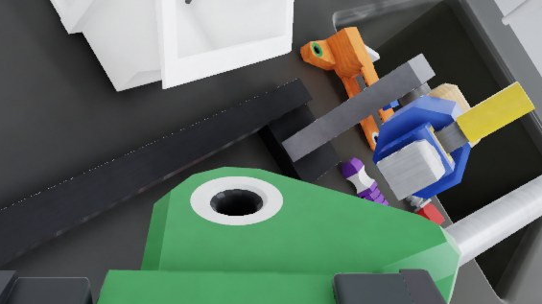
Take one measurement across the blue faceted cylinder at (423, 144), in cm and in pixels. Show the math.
Actual span ≈ 6.0 cm
Opposite edges: (401, 108), (449, 187)
Apparent span = sqrt((449 - 401)^2 + (187 - 108)^2) = 92 px
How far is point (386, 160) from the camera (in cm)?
30.7
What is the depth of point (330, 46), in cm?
60.1
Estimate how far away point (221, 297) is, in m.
0.08
